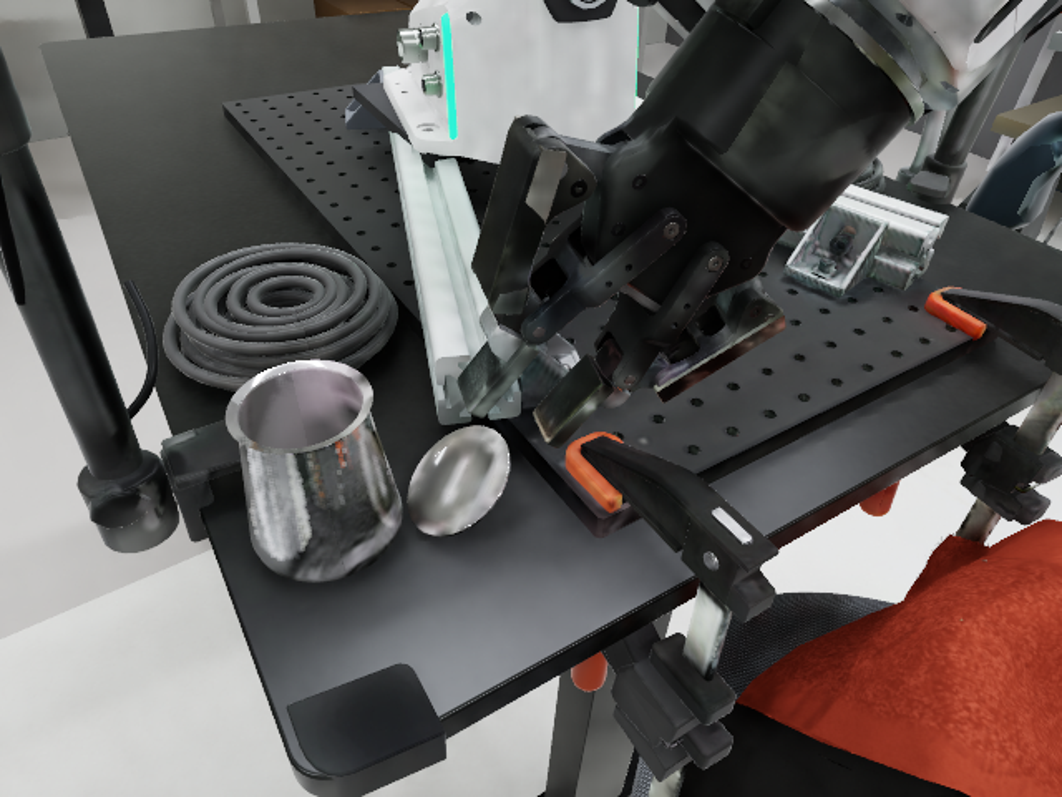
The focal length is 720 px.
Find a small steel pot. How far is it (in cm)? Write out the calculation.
Position in the image: (304, 522)
Endpoints: (292, 362), (338, 579)
Size in the image = √((338 − 292)² + (579 − 362)²) = 222 px
Actual size ≈ 8.7 cm
Depth = focal length × actual size ÷ size in the image = 720 × 8.7 ÷ 222 = 28.2 cm
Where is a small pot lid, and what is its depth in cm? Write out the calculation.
Position in the image: (480, 464)
Endpoints: (414, 525), (502, 437)
Size in the image = √((502 − 414)² + (525 − 437)²) = 124 px
Actual size ≈ 5.3 cm
Depth = focal length × actual size ÷ size in the image = 720 × 5.3 ÷ 124 = 30.8 cm
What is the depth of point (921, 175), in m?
0.581
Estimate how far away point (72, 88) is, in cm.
75.0
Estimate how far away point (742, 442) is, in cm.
34.3
